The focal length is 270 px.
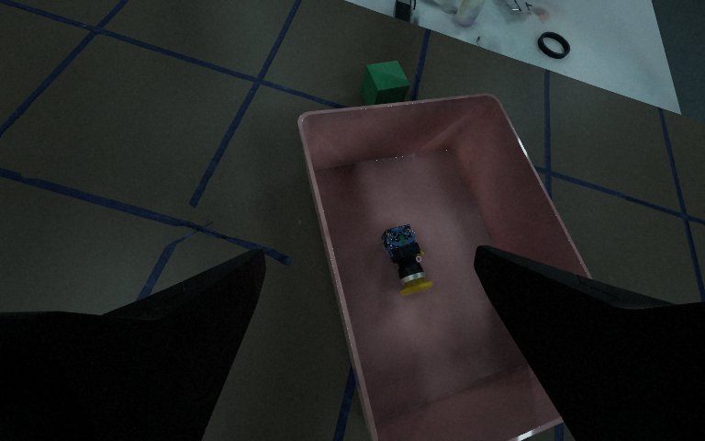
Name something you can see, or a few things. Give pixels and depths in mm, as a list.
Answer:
- green cube [381, 78]: 381 mm

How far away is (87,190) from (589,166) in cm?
71.7

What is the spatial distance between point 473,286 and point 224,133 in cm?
38.5

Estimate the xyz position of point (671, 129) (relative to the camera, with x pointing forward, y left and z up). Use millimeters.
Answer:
(513, -601, 172)

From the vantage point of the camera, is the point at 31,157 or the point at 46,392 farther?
the point at 31,157

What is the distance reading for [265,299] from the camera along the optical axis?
308 millimetres

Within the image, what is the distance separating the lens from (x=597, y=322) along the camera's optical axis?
2.50 inches

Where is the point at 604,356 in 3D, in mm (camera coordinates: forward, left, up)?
(62, -58, -31)

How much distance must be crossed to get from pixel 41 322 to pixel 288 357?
29.0cm

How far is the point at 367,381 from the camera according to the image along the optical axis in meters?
0.291

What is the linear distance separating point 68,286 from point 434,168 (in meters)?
0.455

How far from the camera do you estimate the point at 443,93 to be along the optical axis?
18.04 inches

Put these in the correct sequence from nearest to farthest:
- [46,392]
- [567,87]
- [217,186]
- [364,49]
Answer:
[46,392] → [217,186] → [364,49] → [567,87]

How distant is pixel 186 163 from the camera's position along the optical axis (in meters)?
0.349

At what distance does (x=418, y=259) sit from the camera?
1.127ft

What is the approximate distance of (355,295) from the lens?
0.319 meters

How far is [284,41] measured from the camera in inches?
17.52
